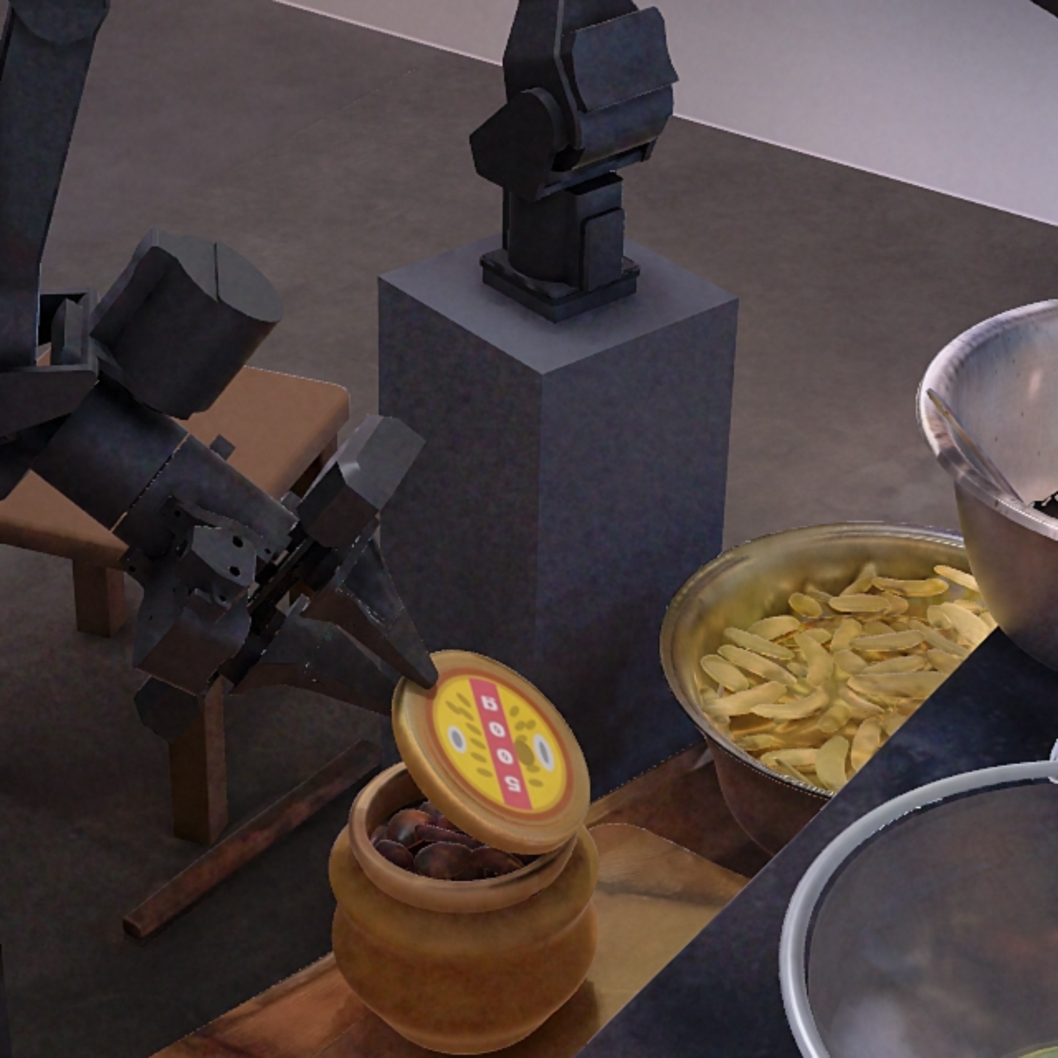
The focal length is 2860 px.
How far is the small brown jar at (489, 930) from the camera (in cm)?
134.2
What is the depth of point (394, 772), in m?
1.36
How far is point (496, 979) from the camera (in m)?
1.31
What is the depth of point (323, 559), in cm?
126.0
